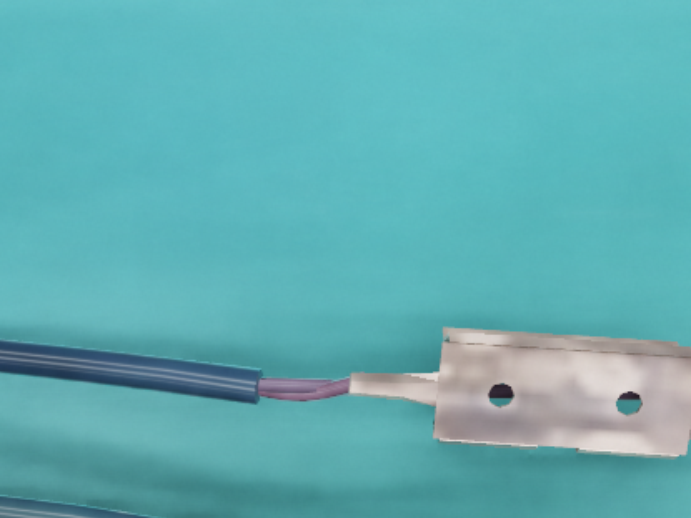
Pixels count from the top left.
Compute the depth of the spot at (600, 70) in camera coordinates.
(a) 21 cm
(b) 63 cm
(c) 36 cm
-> (a)
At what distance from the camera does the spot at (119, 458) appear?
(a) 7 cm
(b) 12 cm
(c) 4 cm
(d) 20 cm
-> (d)
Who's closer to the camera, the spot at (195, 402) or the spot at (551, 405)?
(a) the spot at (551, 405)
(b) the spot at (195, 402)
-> (a)
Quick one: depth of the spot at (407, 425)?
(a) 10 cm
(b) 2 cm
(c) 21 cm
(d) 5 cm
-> (c)
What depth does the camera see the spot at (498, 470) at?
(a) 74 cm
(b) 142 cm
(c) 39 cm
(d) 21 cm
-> (d)
